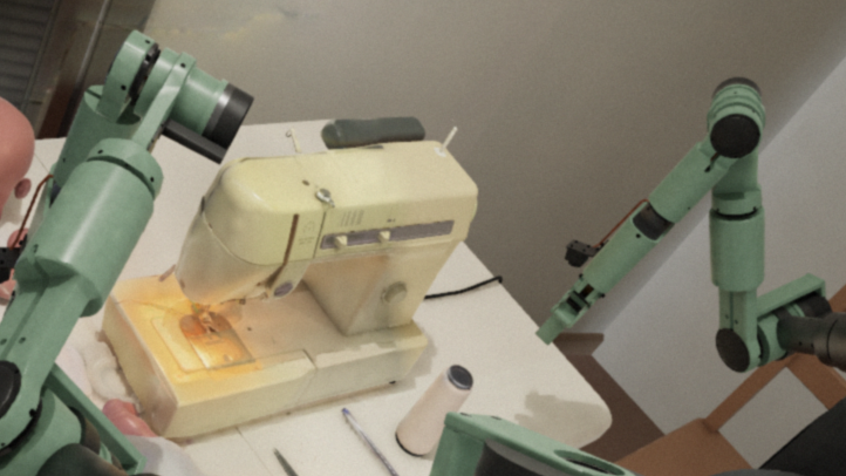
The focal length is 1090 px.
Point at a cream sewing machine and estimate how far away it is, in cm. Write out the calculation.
Location: (248, 342)
Edge pixels: (103, 317), (471, 221)
Size in pixels = sqrt((471 - 103)**2 + (317 - 221)**2) = 380 px
True size ~ 43.6 cm
Distance = focal length * true size / size in pixels = 1090 * 43.6 / 380 = 125.1 cm
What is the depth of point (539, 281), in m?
2.753
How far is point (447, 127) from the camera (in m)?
2.159
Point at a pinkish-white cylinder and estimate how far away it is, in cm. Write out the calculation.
Location: (417, 442)
Edge pixels: (404, 451), (463, 367)
Size in pixels = sqrt((463 - 404)**2 + (451 - 367)**2) = 103 px
True size ~ 13.3 cm
Distance = focal length * true size / size in pixels = 1090 * 13.3 / 103 = 140.7 cm
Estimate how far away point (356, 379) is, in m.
1.355
